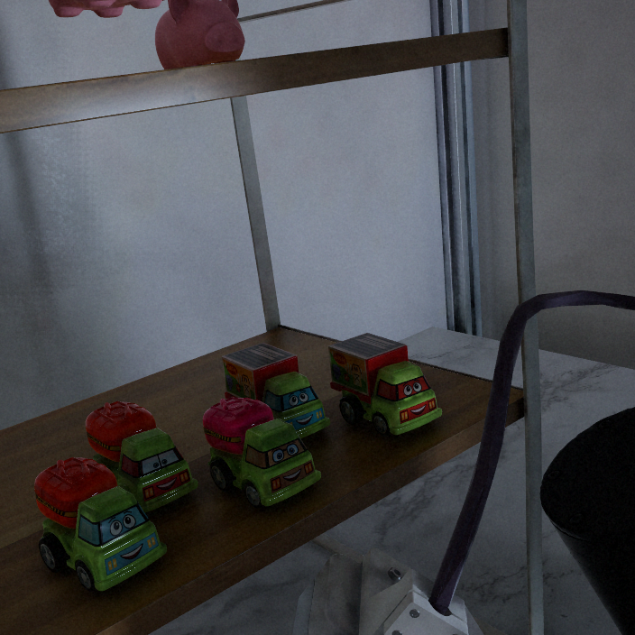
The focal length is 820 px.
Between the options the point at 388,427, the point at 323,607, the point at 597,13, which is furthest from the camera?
the point at 597,13

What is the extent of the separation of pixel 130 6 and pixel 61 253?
8.41 inches

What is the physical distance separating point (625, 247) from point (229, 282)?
41.7 cm

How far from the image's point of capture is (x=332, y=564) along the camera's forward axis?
11.18 inches

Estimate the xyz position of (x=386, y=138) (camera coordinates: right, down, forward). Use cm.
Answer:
(7.6, -19.8, 91.2)

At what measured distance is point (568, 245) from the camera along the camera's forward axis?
3.033 ft

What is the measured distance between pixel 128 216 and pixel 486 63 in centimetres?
46.5

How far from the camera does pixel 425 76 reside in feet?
3.080

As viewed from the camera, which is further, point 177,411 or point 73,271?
point 73,271

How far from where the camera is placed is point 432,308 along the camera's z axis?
3.330 ft

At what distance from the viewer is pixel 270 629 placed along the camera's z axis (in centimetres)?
50.2

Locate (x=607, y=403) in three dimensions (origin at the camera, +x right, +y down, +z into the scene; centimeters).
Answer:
(26.6, 7.9, 76.5)

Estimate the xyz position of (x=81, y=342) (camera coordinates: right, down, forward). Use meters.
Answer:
(-0.205, 0.021, 0.697)

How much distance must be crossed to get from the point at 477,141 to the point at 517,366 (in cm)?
27.9

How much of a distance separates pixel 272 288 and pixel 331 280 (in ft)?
1.128

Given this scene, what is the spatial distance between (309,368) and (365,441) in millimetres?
104

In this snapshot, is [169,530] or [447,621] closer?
[447,621]

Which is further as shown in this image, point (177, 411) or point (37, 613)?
point (177, 411)

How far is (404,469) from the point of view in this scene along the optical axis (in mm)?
355

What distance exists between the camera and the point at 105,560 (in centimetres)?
27.7

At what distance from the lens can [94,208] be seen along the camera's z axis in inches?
26.99

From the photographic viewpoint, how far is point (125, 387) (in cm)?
47.6

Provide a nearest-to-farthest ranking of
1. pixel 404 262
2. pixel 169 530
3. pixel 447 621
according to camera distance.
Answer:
pixel 447 621 → pixel 169 530 → pixel 404 262
